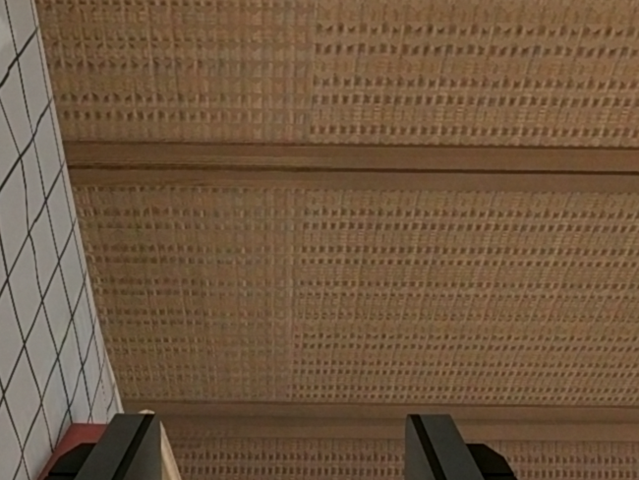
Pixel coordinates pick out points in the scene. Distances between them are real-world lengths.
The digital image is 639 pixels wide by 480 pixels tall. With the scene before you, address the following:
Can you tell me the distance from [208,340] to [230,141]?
37.6cm

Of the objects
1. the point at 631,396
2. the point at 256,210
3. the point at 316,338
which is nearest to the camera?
the point at 256,210

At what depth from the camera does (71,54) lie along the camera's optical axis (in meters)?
0.810

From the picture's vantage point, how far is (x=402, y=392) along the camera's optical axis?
1.262 metres

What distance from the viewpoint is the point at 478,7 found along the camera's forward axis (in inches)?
30.75

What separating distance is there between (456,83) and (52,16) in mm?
419

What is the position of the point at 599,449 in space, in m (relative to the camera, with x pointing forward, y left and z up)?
(1.316, -0.449, -0.334)

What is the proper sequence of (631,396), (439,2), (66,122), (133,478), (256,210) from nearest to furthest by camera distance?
(133,478) → (439,2) → (66,122) → (256,210) → (631,396)

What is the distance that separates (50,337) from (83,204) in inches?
18.99

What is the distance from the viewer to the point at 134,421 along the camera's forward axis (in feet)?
0.420

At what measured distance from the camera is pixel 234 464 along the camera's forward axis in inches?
51.03

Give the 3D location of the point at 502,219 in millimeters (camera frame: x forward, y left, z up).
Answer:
(984, -224, 25)

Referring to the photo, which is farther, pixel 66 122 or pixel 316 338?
pixel 316 338

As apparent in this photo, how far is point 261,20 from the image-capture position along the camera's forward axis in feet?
2.580

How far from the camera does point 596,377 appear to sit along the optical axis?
1.234 meters

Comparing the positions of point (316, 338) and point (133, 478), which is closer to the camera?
point (133, 478)

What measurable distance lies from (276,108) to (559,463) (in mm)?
800

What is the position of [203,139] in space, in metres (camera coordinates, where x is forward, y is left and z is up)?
(0.887, 0.129, 0.113)

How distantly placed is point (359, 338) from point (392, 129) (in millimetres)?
383

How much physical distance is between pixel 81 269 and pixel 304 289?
53.5 centimetres

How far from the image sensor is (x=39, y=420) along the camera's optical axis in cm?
47.9

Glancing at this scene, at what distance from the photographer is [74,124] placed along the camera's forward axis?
2.855ft

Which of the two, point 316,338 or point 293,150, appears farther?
point 316,338
